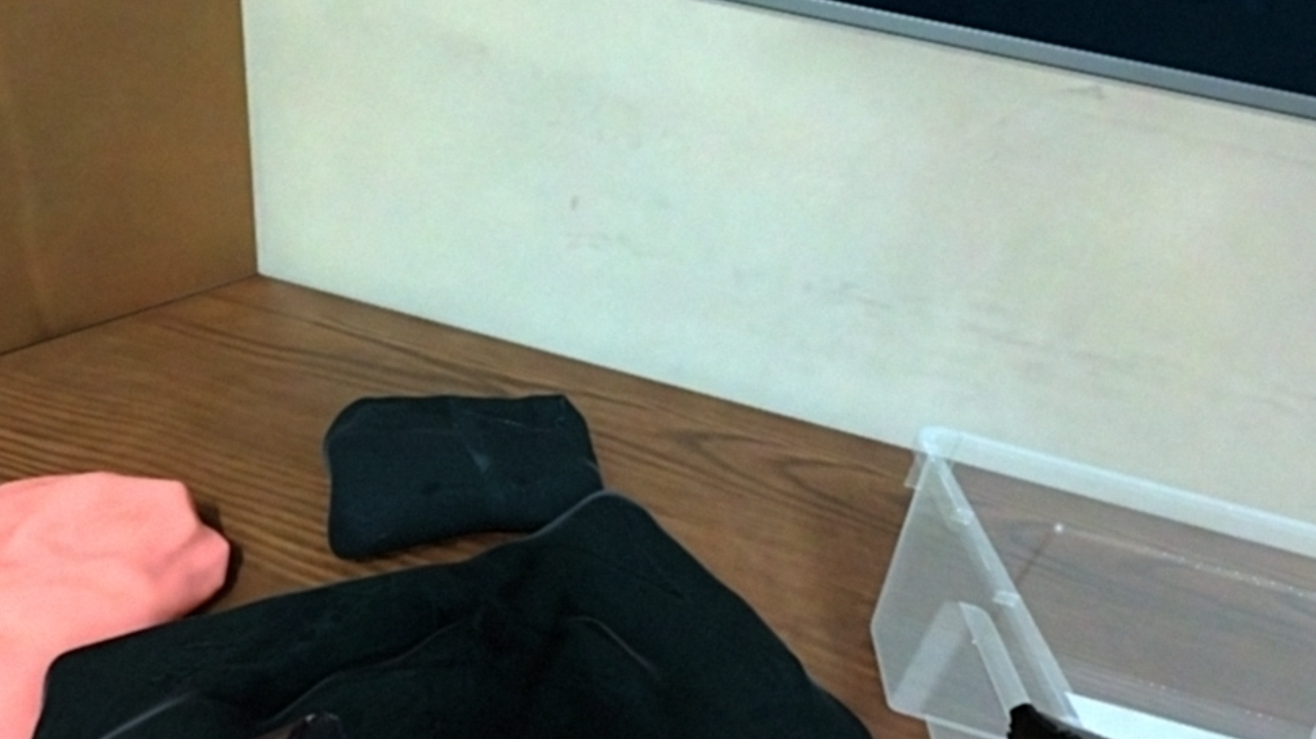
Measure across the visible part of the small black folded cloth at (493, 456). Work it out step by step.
True span ≈ 17.7 cm
Edges: (330, 482), (590, 442)
Apparent span = sqrt((590 - 330)^2 + (482 - 442)^2) = 263 px
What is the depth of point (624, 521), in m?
0.329
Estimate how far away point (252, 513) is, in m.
0.352
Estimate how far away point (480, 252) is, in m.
0.610
